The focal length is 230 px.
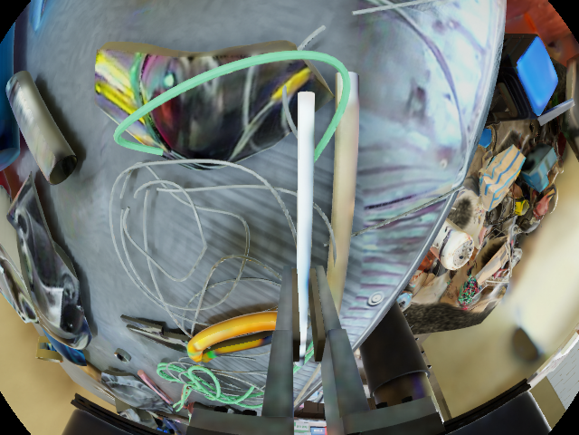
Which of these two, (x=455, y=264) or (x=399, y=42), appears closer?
(x=399, y=42)

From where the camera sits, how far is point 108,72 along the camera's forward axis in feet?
0.33

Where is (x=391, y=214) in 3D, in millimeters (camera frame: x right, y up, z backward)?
(77, 2, -165)

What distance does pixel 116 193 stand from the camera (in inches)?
6.27

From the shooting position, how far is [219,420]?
4.1 centimetres

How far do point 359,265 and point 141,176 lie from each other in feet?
0.62

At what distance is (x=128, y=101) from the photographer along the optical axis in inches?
4.45

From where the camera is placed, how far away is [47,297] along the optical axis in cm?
15.2

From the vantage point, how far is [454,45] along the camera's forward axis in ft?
0.37

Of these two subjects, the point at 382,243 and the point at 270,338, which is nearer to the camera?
the point at 382,243

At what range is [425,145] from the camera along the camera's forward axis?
0.475 feet

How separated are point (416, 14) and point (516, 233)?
6.301 feet

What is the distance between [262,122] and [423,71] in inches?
4.81

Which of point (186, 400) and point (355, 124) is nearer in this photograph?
point (355, 124)

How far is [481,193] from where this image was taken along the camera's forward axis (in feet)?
3.56

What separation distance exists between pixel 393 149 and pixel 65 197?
0.30m

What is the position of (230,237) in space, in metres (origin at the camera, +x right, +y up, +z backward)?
(-0.045, -0.016, -0.173)
